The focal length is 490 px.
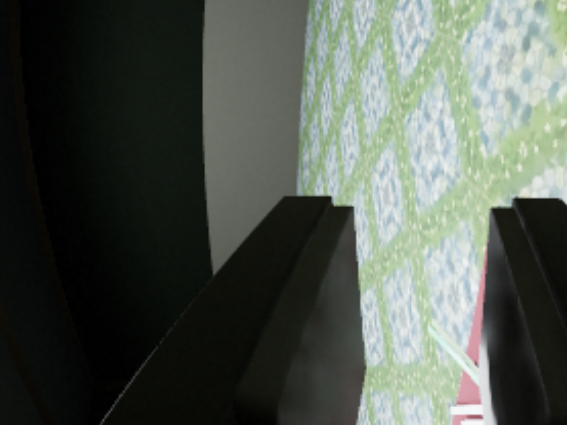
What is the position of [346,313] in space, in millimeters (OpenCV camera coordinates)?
(7, 12, 55)

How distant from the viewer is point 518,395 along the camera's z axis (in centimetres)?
3.3

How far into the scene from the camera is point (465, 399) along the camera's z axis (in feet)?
1.357

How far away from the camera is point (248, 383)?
0.031 meters

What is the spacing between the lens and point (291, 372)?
0.033 metres

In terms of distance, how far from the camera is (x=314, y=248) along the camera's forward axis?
0.164 ft

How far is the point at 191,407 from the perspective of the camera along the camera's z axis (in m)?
0.029

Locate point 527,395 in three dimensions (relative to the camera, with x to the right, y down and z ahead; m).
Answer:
(0.017, 0.013, 0.030)

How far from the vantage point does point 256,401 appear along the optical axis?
30 mm

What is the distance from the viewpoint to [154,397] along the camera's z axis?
3.0 centimetres

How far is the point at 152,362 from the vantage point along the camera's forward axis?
3.4 cm

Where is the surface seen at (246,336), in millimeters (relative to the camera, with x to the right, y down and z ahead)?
(-3, 9, 35)
